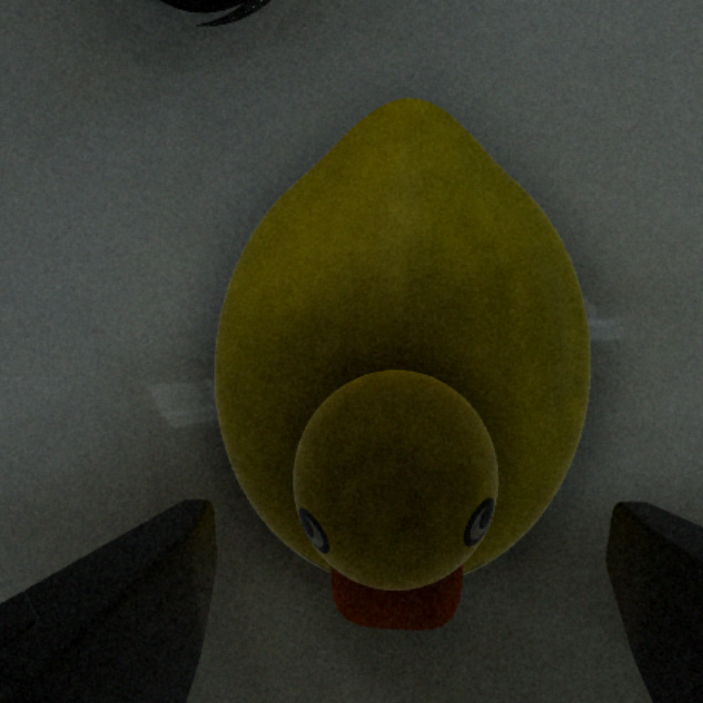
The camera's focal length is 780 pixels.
Depth-wise, of the yellow duck at (375,443) and the point at (524,167), the nearer is the yellow duck at (375,443).
Looking through the camera, the point at (400,625) is about 4.8in away.
The point at (33,281) appears at a camera distance of 6.8in.
Of the point at (381,290) and the point at (228,85), the one in front from the camera's view is the point at (381,290).
As the crow flies, the point at (381,290) to the yellow duck at (375,443) is 1.5in.
The distance between the lens and the point at (282,689) is 6.6in.
The camera sees the point at (409,36) at a depth of 7.1in.
From the point at (282,689) to the point at (228,85) it is 5.4in.
